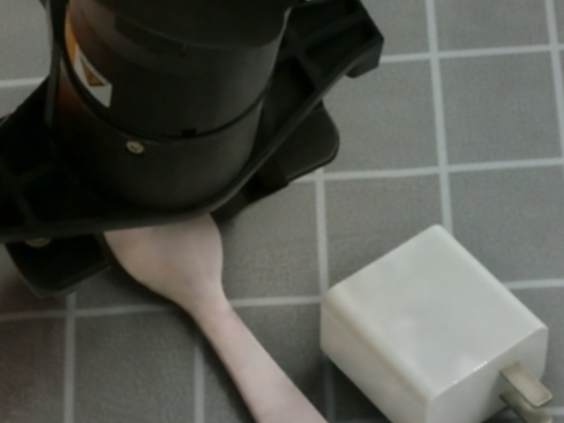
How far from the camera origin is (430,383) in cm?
89.8

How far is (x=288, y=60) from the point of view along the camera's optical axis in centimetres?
90.6

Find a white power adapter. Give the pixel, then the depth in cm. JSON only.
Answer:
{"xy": [457, 360], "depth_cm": 90.3}

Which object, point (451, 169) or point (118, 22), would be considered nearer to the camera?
point (118, 22)

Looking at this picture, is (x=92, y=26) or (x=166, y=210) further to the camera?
(x=166, y=210)

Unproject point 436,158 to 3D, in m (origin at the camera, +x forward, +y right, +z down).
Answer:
(0.989, 0.049, -0.017)

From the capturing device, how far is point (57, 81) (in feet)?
2.824

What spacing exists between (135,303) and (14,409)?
0.171ft

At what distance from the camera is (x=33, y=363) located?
3.112 ft

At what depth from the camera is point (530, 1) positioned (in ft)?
3.374

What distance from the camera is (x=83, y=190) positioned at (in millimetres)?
882

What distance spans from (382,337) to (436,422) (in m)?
0.029

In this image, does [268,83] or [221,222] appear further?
[221,222]

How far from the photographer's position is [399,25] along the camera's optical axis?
3.365ft

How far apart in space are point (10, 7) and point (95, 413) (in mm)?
170

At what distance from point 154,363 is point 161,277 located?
0.091 feet

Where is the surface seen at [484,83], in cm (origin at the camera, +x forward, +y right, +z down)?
(100.8, 6.5, -4.1)

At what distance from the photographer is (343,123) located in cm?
100.1
